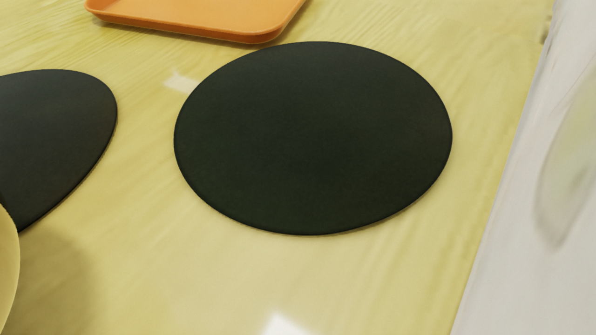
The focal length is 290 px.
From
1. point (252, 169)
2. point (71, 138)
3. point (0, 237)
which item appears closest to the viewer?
point (0, 237)

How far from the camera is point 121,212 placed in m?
0.159

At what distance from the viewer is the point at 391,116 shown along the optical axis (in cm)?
19.3

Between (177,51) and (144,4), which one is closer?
(177,51)

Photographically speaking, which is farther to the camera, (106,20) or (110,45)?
(106,20)

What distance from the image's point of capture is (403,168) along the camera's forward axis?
164 mm

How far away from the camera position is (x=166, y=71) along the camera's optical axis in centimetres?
24.1

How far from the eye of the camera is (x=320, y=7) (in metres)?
0.300

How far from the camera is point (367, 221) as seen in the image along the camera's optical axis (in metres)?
0.145

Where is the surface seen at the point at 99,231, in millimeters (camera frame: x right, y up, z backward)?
(-103, -33, -153)

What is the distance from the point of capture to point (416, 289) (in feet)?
0.421

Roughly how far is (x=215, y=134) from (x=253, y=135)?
25mm

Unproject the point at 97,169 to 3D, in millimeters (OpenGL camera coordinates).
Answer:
(-123, -1, -179)

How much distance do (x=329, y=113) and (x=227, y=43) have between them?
133 millimetres

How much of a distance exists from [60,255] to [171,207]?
55 mm

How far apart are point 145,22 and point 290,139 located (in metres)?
0.202

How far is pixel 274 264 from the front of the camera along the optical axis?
0.138 meters
